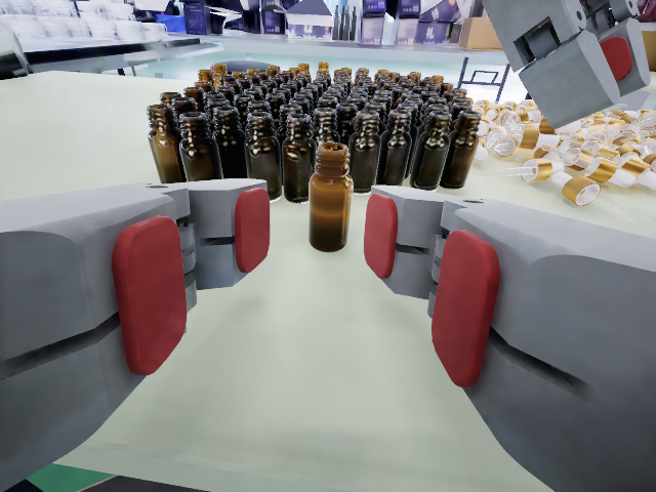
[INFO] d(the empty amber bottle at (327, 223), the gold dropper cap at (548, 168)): 22 cm.
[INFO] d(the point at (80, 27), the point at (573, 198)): 152 cm.
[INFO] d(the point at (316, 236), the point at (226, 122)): 10 cm.
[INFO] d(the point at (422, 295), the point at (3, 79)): 81 cm.
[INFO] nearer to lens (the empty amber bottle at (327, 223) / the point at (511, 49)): The empty amber bottle at (327, 223).
